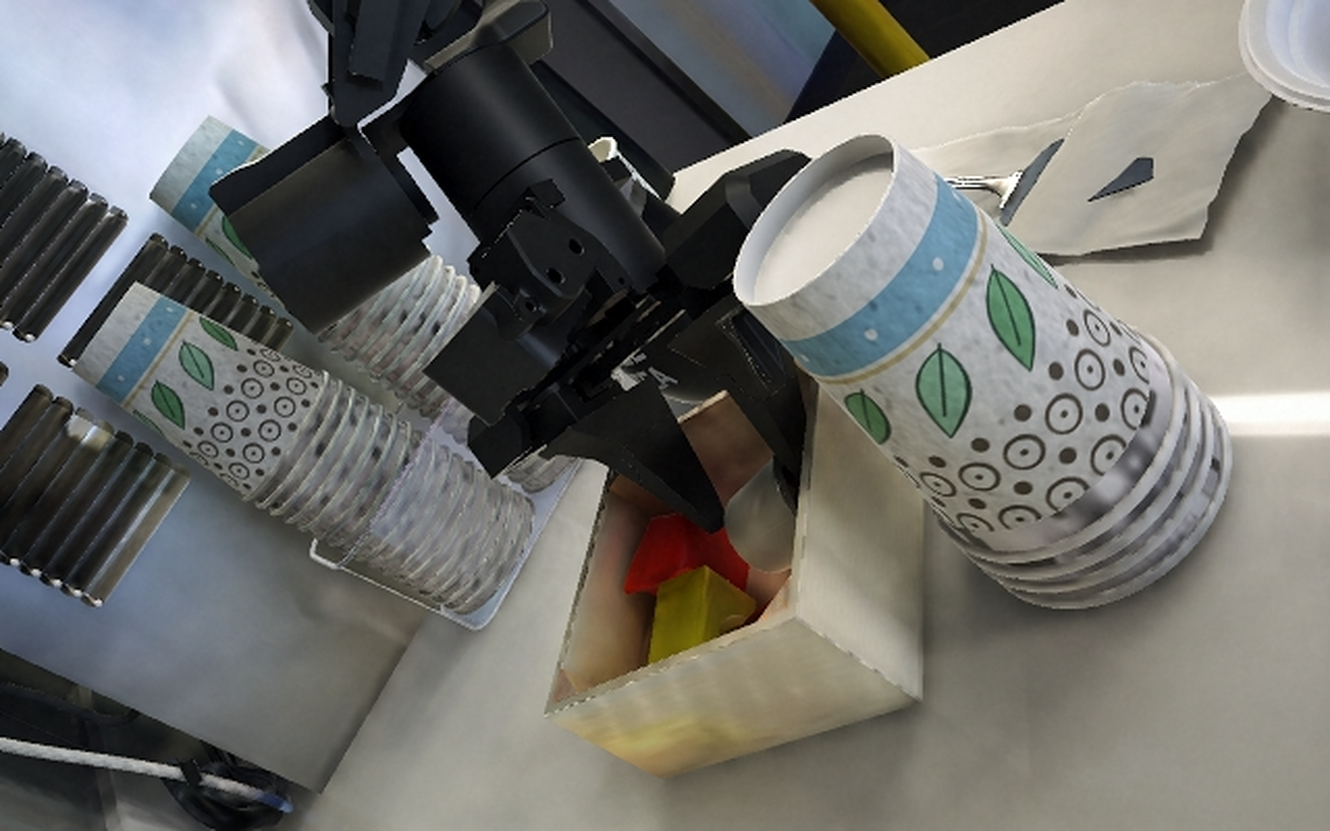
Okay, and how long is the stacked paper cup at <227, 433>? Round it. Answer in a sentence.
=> In real life, the stacked paper cup at <227, 433> is about 12 centimetres long.
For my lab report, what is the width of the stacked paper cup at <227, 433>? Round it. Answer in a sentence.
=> For the stacked paper cup at <227, 433>, the width is 7 centimetres.
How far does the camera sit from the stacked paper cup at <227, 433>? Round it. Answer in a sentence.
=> The camera sees the stacked paper cup at <227, 433> at a depth of 57 centimetres.
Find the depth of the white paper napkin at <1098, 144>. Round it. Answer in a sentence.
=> The white paper napkin at <1098, 144> is at a depth of 43 centimetres.
